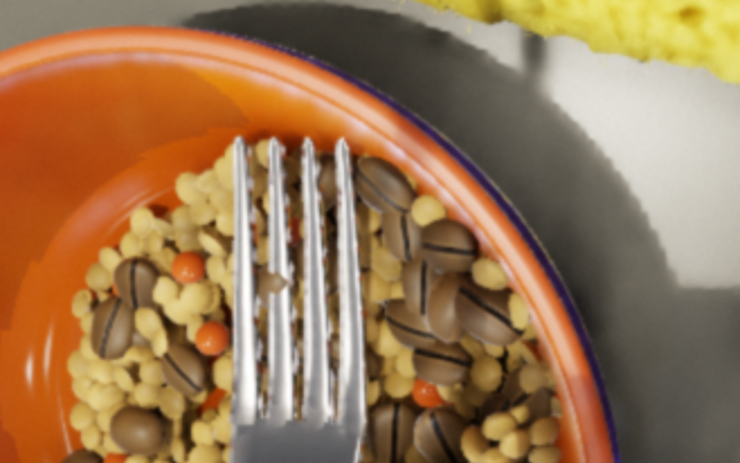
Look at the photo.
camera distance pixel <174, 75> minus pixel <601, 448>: 2.7cm
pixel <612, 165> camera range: 21.6cm
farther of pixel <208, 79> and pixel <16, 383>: pixel <16, 383>
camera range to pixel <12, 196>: 23.1cm
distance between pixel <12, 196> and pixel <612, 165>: 10.7cm
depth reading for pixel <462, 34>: 22.0cm
